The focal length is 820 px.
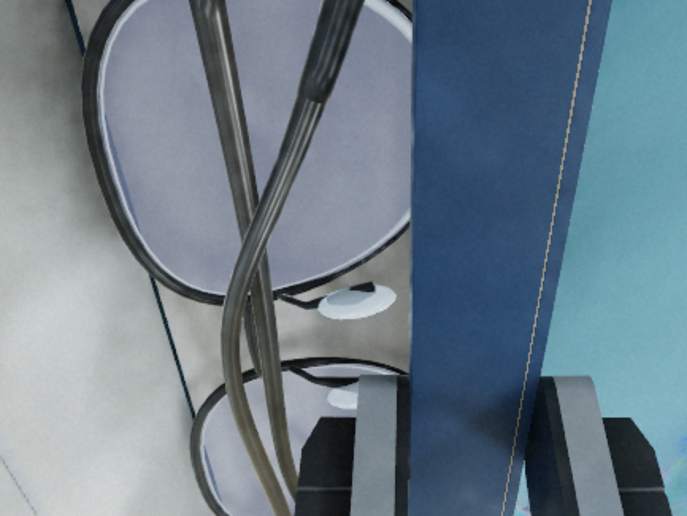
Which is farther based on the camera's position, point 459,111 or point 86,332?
point 86,332

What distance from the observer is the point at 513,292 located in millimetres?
95

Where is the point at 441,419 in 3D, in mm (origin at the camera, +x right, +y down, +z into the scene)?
(13, 22, 111)

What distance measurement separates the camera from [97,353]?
0.384ft

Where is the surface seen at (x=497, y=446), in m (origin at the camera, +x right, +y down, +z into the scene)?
(0.022, 0.027, 0.118)

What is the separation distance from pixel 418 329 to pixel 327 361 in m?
0.041

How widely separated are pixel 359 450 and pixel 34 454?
4.6 centimetres

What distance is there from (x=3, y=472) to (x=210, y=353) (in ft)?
0.118

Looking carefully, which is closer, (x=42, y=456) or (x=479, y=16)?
(x=479, y=16)

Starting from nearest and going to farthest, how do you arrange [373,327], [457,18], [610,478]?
[457,18]
[610,478]
[373,327]

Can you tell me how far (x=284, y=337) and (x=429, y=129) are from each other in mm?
64

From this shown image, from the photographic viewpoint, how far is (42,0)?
3.52 inches

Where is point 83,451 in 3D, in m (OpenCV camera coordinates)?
(-0.038, 0.028, 0.122)

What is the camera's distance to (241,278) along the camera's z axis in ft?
0.306

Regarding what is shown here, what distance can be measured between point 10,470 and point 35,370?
1.5cm

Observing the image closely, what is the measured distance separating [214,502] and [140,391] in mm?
37

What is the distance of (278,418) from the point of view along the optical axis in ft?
0.377

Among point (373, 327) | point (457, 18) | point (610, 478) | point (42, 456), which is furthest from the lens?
point (373, 327)

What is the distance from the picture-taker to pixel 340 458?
10.3 centimetres

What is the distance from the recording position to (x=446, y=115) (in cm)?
7.7

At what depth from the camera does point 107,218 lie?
10.9cm

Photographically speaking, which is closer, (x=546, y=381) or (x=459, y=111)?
(x=459, y=111)

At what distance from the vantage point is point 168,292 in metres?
0.124
